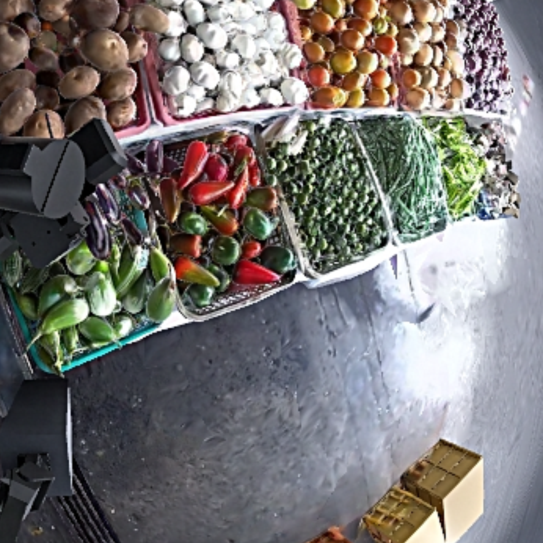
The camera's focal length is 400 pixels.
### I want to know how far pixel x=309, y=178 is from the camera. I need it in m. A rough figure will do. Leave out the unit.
0.87

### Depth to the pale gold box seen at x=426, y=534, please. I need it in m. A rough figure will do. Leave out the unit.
1.45

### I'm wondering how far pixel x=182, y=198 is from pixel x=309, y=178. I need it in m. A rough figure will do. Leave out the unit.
0.29

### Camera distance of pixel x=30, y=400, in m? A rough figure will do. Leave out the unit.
0.78

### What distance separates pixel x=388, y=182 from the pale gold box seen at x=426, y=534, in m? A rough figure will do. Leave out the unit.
1.53

